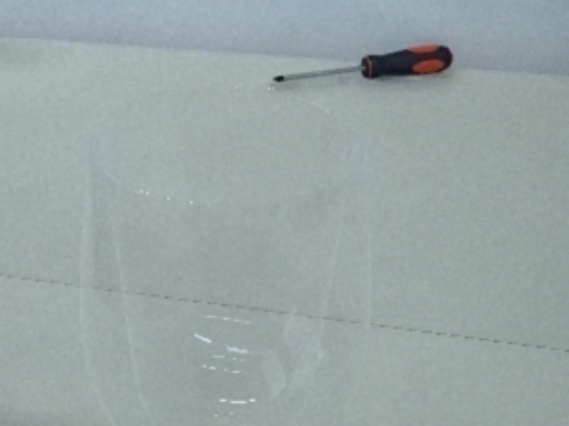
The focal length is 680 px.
Input: what's the real distance the clear wine glass @ column 219, row 193 to the spot at column 115, row 54
A) 11.3 inches
B) 41.4 inches
C) 21.6 inches
D) 79.3 inches
Output: C
Input: What's the length of the vector from the spot at column 503, row 153 to the spot at column 535, row 261?
A) 9.6 inches
B) 5.5 inches
Output: B
Input: Tell me which of the clear wine glass @ column 219, row 193 and the spot at column 10, row 221 sits nearer to the lens.
A) the spot at column 10, row 221
B) the clear wine glass @ column 219, row 193
Output: B
Input: Would the spot at column 115, row 54 be more than 40 inches from the camera in this shot?
A) No
B) Yes
Output: A
Input: how far apart the spot at column 10, row 221 and the spot at column 550, row 284
A) 42.6 inches
B) 19.0 inches
C) 28.4 inches
D) 12.7 inches
Output: D
Input: How long would a straight line from the spot at column 533, row 189 to the spot at column 337, row 86 be?
A) 5.0 inches
B) 8.4 inches
Output: B
Input: How far is the spot at column 535, row 261 from where the picture was taken?
A) 16.4 inches
B) 54.5 inches
C) 29.9 inches
Output: A
